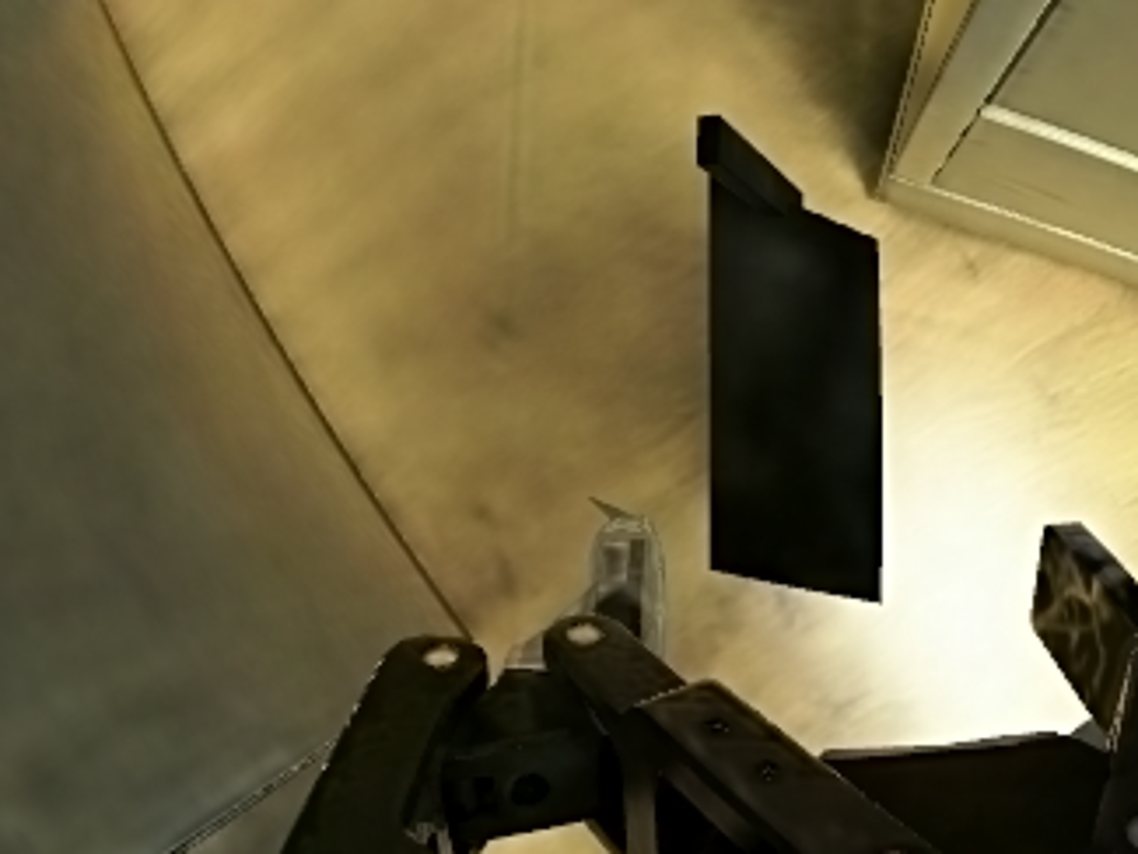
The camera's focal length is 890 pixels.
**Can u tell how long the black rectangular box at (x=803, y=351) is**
0.103 m

